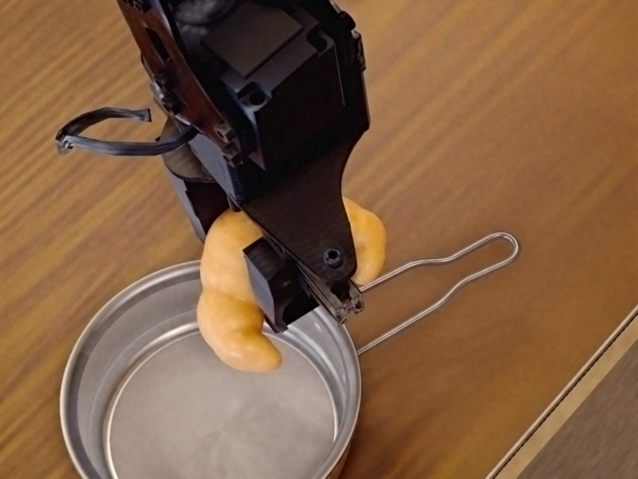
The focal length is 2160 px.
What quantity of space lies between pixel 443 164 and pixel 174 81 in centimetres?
23.4

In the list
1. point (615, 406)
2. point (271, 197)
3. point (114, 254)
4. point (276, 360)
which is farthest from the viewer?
point (114, 254)

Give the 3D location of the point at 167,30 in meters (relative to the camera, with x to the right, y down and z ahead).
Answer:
(-0.037, -0.052, 0.533)

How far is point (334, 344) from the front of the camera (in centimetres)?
71.4

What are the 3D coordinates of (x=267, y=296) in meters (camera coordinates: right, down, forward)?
(-0.015, 0.017, 0.642)

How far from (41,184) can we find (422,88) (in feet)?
0.470

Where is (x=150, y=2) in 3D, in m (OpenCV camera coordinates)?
(-0.041, -0.058, 0.528)

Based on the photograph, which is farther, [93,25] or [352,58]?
[93,25]

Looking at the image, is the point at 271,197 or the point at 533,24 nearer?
the point at 271,197

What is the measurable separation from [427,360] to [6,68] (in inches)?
7.97

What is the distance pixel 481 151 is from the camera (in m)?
0.777

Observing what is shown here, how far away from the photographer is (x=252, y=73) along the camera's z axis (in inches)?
21.46

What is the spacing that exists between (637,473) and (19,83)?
1.040ft

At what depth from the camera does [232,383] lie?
73.9 cm

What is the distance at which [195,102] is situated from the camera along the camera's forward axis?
55.6cm

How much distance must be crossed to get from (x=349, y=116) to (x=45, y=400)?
0.185 metres

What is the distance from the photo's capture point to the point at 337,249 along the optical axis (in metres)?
0.607

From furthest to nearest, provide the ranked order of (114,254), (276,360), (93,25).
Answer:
(93,25), (114,254), (276,360)

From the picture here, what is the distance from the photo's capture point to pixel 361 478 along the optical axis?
0.719m

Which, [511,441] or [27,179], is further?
[27,179]

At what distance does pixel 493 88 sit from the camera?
790 mm

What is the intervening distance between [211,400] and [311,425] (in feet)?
0.118

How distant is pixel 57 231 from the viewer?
2.551 ft
